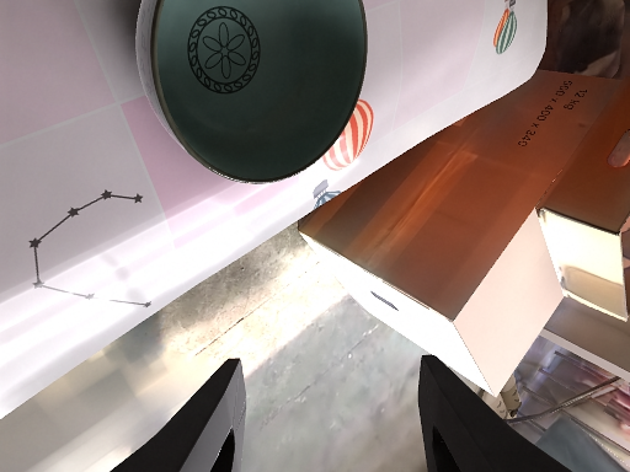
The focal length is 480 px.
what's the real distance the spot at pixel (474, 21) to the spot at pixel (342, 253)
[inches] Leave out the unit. 21.9
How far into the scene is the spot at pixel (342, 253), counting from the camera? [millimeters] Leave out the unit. 883
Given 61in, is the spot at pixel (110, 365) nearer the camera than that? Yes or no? yes
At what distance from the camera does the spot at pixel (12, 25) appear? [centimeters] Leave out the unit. 18.8
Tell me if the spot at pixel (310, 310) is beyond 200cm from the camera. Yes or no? no
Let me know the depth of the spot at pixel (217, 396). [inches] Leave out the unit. 3.5
